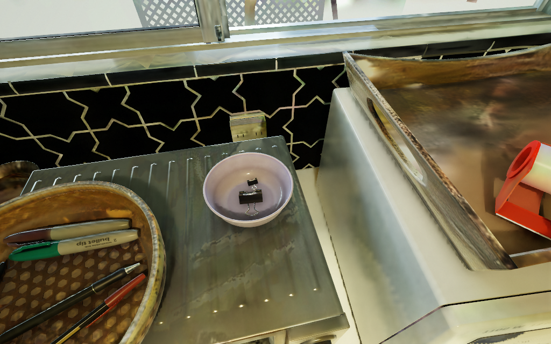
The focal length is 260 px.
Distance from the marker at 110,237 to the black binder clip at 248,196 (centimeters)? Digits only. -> 17.3
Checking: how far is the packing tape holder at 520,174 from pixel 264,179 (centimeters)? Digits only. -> 29.9
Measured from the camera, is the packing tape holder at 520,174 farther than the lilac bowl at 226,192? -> No.
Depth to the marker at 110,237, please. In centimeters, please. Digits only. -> 31.5
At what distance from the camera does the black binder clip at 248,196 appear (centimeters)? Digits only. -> 36.4
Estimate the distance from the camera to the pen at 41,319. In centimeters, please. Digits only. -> 26.5
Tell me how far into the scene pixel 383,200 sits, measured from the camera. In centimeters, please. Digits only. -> 33.3
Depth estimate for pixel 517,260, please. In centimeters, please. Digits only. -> 20.1
